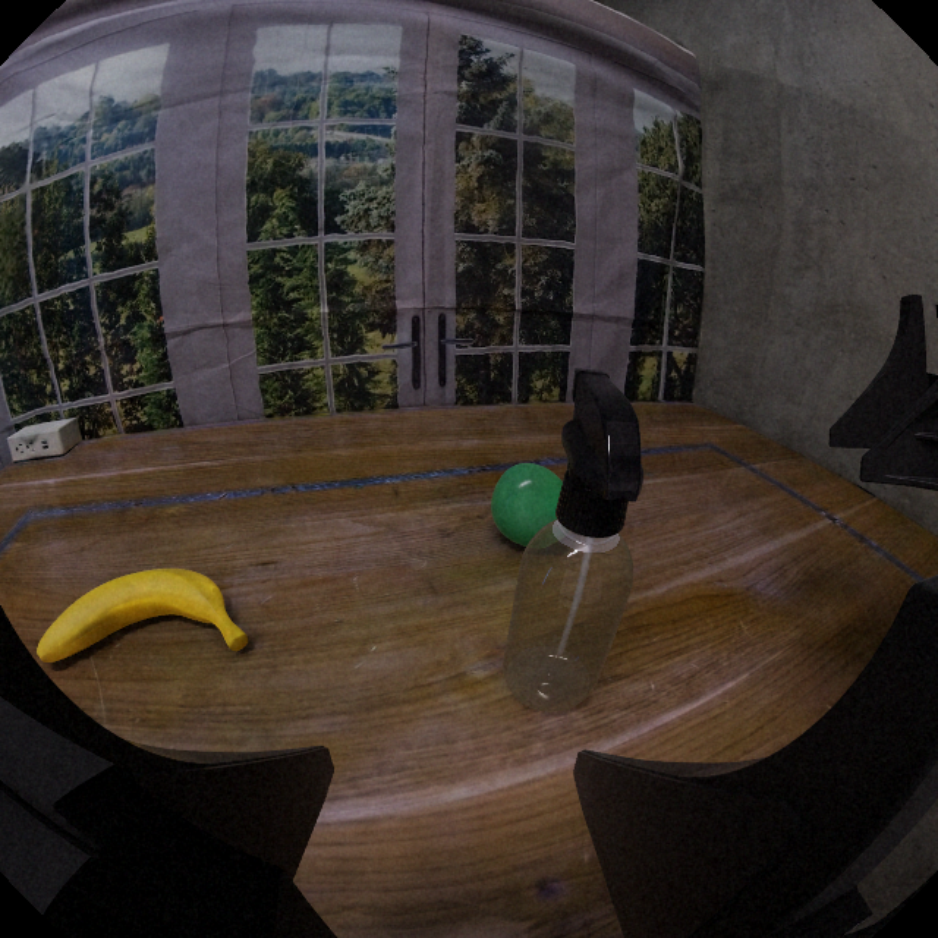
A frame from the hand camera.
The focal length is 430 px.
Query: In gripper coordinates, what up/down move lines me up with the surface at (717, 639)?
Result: Down: 7.1 cm.
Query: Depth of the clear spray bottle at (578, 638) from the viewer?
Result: 18.4 cm.
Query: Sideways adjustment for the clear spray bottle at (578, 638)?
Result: Right: 5.6 cm.
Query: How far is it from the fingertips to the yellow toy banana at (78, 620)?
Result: 28.2 cm.
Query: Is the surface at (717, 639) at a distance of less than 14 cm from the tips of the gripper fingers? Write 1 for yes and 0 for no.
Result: 0
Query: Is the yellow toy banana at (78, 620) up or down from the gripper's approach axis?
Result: Down.
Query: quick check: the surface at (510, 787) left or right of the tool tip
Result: Right.
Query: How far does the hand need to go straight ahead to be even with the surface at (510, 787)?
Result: 5.4 cm.
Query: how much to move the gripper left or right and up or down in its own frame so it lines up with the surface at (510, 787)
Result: Right: 2.6 cm, then down: 8.7 cm.
